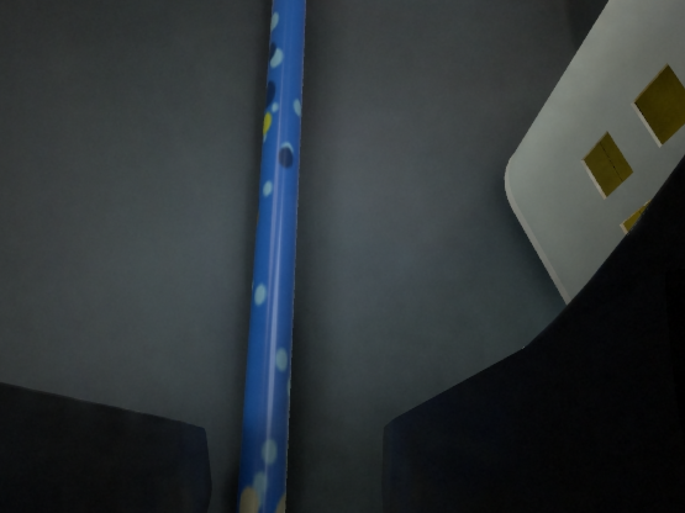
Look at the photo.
(1) Which of these two is further from the camera: point x=395, y=201, point x=574, y=72?
Solution: point x=395, y=201
(2) I need the actual distance from point x=438, y=126 to point x=535, y=95, not the on-screen one.
Solution: 2.9 cm
(3) Point x=125, y=78 and point x=304, y=423: which is further from the camera?
Solution: point x=125, y=78
(4) Work out how far point x=535, y=95 is from the camera's viewpoint.
Solution: 15.4 cm
(5) Need the closer of point x=438, y=126 and point x=657, y=65 to the camera.
Solution: point x=657, y=65
